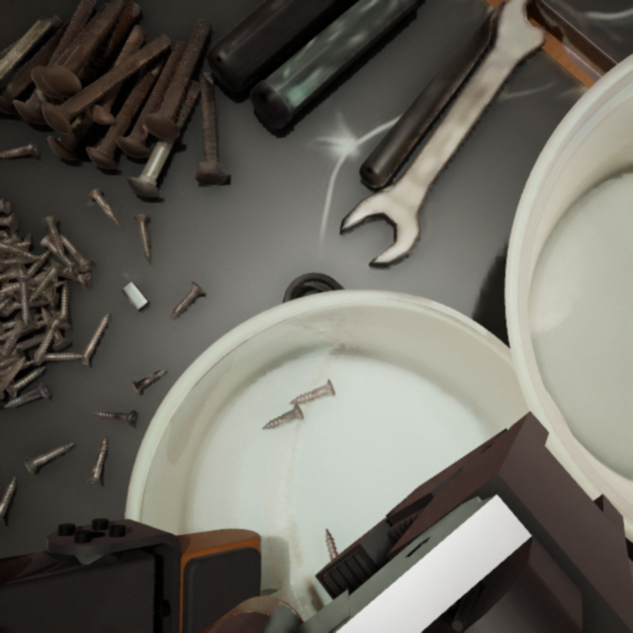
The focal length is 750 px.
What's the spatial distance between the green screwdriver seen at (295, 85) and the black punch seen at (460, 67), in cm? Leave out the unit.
7
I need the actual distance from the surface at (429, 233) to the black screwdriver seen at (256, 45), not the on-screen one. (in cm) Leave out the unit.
10
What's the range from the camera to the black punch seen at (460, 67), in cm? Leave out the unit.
30
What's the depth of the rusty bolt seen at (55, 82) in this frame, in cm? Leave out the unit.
28
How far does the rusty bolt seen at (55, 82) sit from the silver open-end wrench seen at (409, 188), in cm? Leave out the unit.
14
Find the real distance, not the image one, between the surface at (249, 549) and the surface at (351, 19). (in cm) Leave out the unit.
21
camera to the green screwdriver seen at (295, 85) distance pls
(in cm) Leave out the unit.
29
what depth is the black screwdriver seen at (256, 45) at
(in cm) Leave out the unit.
29
